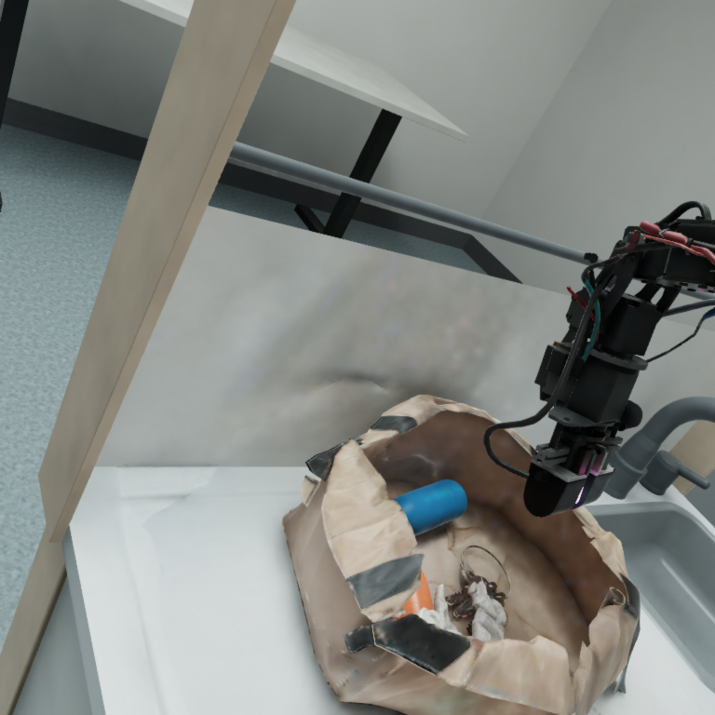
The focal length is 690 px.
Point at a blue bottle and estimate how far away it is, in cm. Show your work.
Position in the image: (424, 500)
Opposite edges: (425, 486), (441, 525)
Size in pixels = sqrt((441 - 425)^2 + (525 - 486)^2) = 42 px
Real size: about 3.3 cm
Depth = focal length * real size / size in pixels = 690 * 3.3 / 42 = 54.2 cm
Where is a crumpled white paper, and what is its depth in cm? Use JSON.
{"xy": [491, 630], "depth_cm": 46.3}
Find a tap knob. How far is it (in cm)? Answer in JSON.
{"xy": [663, 468], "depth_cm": 79.7}
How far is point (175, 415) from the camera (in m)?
0.46
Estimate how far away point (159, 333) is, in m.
0.41
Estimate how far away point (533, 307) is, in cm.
55.2
